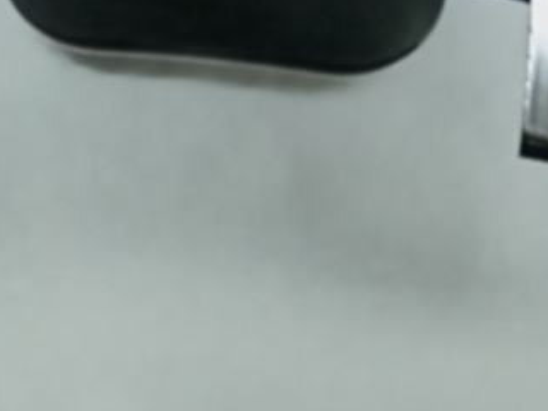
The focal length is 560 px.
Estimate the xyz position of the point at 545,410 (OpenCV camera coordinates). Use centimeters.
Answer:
(7.7, 5.3, 13.6)

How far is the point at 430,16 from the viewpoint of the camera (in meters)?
0.11

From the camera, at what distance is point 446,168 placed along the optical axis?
128mm

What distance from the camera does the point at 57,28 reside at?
106mm

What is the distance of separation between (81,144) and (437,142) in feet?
0.27

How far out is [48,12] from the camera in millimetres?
104

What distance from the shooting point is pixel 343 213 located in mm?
127

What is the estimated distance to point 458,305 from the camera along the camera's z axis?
0.13 meters

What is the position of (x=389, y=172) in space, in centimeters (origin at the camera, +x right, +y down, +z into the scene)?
(2.6, -0.8, 12.7)

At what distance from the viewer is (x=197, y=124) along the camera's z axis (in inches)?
4.81

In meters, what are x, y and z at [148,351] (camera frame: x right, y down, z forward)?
(-0.029, 0.034, 0.125)

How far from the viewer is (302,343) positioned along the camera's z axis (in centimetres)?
12.8

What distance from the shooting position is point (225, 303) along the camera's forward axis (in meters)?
0.13

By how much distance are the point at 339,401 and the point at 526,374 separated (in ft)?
0.17
